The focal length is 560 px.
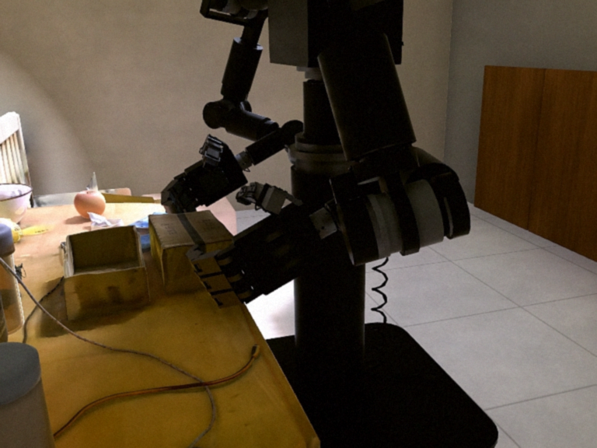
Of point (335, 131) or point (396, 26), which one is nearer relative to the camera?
point (396, 26)

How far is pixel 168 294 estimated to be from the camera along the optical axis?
102.0 cm

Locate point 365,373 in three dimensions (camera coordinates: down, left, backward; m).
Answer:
(0.365, -0.164, -1.378)

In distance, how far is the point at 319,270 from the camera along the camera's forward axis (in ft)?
3.771

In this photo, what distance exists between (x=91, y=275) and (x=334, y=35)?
0.563 meters

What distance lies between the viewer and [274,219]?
858 millimetres

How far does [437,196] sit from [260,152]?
0.811 meters

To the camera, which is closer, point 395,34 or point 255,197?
point 255,197

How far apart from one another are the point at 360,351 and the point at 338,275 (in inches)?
8.03

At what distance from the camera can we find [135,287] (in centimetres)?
95.7

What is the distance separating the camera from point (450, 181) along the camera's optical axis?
2.019 ft

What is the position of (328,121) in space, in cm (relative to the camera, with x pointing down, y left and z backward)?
(-19.6, -5.7, -108.1)

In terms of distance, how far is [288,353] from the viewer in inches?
58.50

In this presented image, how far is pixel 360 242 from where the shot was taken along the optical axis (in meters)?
0.606

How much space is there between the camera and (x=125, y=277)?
944 millimetres

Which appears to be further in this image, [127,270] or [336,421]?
[336,421]

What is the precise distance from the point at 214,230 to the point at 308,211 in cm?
18.7
